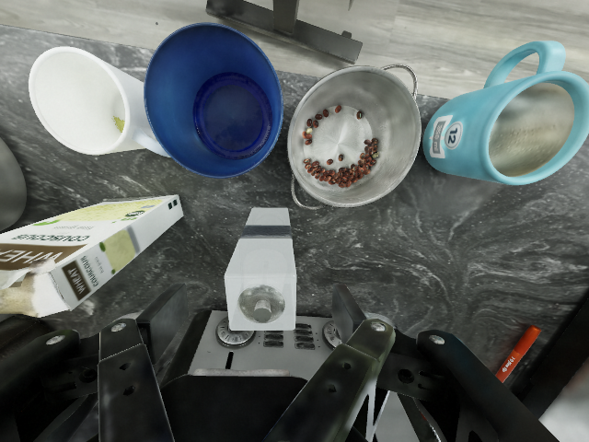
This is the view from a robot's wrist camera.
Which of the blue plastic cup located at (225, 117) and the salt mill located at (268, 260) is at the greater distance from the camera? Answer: That would be the blue plastic cup.
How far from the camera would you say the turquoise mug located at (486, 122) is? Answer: Approximately 180mm.
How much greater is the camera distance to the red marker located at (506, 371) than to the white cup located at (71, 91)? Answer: The red marker located at (506, 371) sits 223mm further back.
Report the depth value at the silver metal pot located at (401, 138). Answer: Maybe 227mm.
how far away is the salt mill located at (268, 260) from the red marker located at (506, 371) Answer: Looks like 499mm.
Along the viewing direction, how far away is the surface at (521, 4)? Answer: That's 963mm.
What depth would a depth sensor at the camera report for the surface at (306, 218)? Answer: Roughly 285mm.
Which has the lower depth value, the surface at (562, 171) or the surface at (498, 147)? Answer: The surface at (498, 147), by the look of it.
